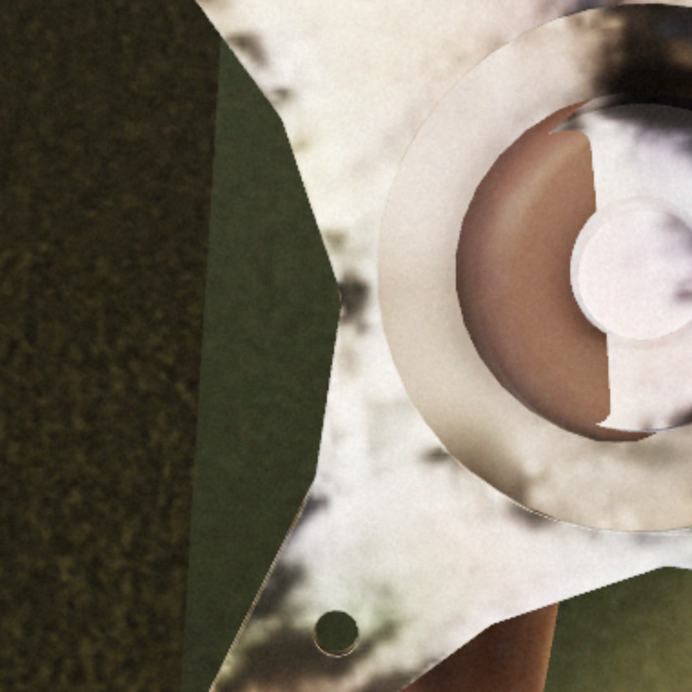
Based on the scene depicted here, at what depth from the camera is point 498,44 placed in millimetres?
450

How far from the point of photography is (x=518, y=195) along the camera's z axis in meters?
0.454

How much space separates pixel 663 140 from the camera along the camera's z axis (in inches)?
17.92

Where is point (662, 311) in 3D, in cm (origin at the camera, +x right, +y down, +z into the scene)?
(3.4, -0.4, 45.3)

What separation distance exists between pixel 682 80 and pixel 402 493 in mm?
54

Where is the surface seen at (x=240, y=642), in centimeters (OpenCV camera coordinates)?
(-1.1, 3.2, 46.0)

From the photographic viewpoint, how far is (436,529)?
0.459 meters

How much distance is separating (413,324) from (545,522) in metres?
0.026

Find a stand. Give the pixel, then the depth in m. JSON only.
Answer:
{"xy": [616, 322], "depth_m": 0.454}

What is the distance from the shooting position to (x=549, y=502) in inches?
18.12

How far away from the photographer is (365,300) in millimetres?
455

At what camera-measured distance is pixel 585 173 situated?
0.456 m

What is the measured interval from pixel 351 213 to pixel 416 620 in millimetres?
45

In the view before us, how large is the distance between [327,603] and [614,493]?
3.4 cm

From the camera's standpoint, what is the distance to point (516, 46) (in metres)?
0.451
